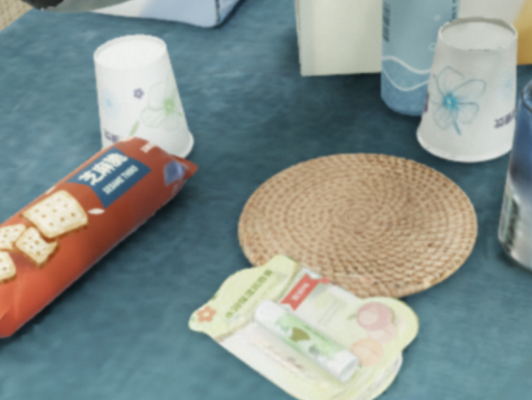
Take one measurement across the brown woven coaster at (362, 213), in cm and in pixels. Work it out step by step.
Actual span ≈ 15.6 cm
Edges: (255, 190), (470, 253)
Span in pixels = √((470 - 255)² + (253 - 190)²) = 224 px
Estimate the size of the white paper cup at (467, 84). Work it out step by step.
Actual span ≈ 10.2 cm
Edges: (464, 161), (470, 17)
Span in pixels = √((470 - 464)² + (161 - 17)²) = 144 px
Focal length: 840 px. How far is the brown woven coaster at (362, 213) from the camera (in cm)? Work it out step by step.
Distance from the camera = focal length · actual span / span in pixels = 840 · 15.6 / 224 = 58.5 cm
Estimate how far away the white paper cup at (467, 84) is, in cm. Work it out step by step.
Distance from the camera = focal length · actual span / span in pixels = 840 · 10.2 / 144 = 59.5 cm
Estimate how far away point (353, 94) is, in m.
0.70
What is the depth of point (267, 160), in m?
0.64
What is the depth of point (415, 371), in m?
0.47
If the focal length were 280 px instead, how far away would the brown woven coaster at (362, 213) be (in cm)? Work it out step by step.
Distance from the camera = focal length · actual span / span in pixels = 280 · 15.6 / 224 = 19.5 cm
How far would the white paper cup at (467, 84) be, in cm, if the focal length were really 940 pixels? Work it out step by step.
Distance from the camera = focal length · actual span / span in pixels = 940 · 10.2 / 144 = 66.6 cm
